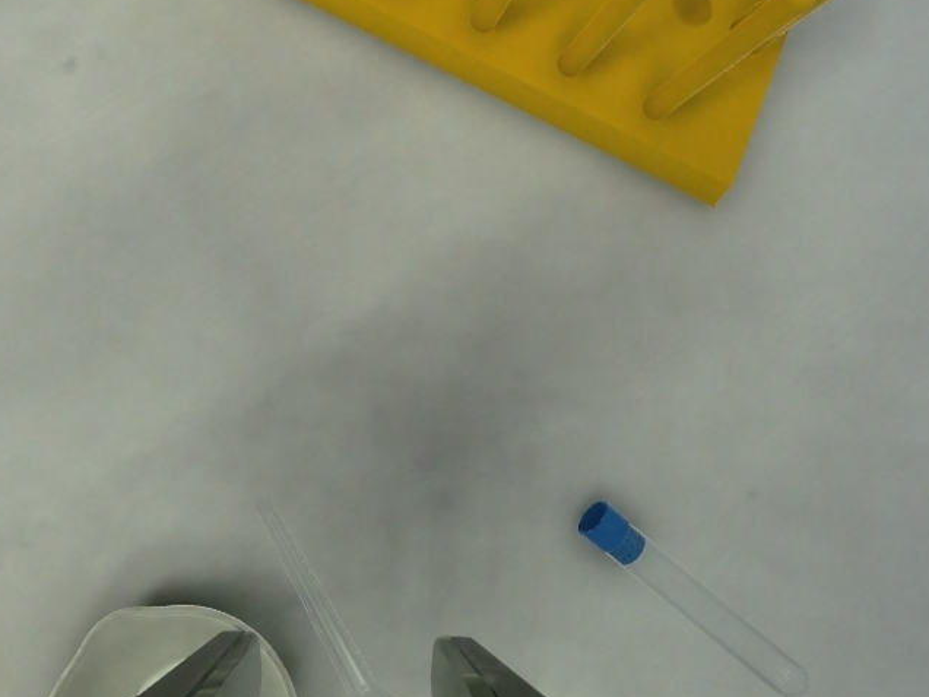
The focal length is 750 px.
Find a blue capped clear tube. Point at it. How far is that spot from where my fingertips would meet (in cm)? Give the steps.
Where the fingertips would meet: pixel (345, 624), depth ≈ 12.3 cm
Blue capped clear tube: pixel (726, 633), depth ≈ 22.7 cm
Forward = object depth - fingertip depth = 22.7 - 12.3 = 10.4 cm
Right of the fingertips ≈ 11.5 cm
Down from the fingertips ≈ 4.7 cm
Total distance = √(forward² + right² + down²) = √(10.4² + 11.5² + 4.7²) = 16.2 cm
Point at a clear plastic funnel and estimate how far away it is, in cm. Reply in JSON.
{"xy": [342, 649], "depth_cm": 20.5}
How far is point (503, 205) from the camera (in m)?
0.251
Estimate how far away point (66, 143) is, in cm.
23.4
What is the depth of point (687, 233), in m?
0.259
